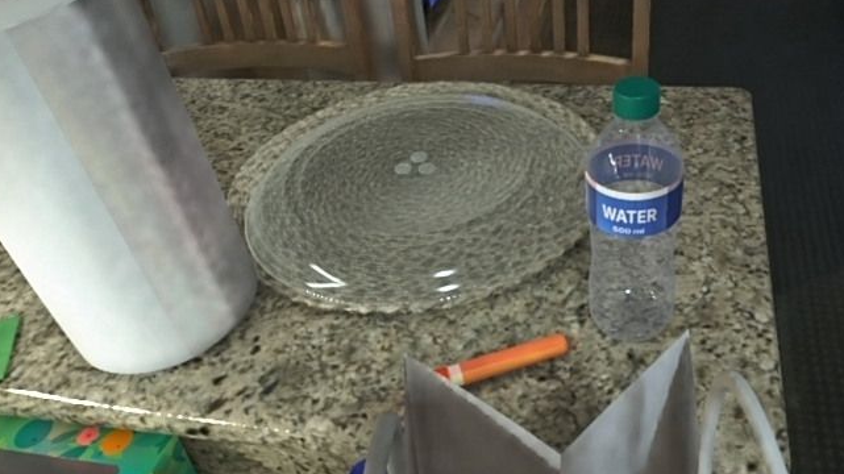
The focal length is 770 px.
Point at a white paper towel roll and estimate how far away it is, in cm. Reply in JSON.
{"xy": [142, 207], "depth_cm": 52.0}
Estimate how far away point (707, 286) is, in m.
0.617
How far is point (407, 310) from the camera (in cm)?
61.7
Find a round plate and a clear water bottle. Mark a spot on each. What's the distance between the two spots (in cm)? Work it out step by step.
Round plate: at (472, 225), depth ≈ 65.0 cm
Clear water bottle: at (615, 198), depth ≈ 48.9 cm
Offset in the image plane ≈ 10.2 cm
Depth offset = 65.0 − 48.9 = 16.1 cm
Distance = √(offset in the image plane² + depth offset²) = √(10.2² + 16.1²) = 19.1 cm
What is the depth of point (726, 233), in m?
0.664
